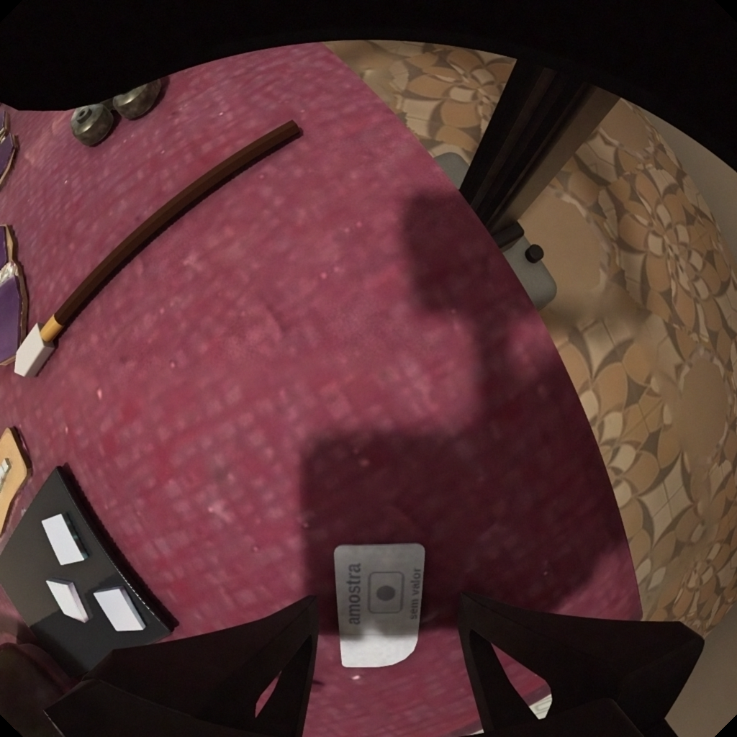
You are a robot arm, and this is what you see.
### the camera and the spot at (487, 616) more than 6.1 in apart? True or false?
False

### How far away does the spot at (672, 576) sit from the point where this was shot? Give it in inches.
Relative to the camera, the spot at (672, 576) sits at a depth of 33.6 in.

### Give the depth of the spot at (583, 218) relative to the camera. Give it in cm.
The z-distance from the camera to the spot at (583, 218) is 94.8 cm.

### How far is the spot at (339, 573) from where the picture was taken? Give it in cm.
In camera coordinates, the spot at (339, 573) has a depth of 9.9 cm.

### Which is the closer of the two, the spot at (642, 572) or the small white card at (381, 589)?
Between the small white card at (381, 589) and the spot at (642, 572), the nearer to the camera turns out to be the small white card at (381, 589).

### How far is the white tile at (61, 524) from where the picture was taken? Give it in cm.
From the viewpoint of this photo, the white tile at (61, 524) is 9.1 cm away.

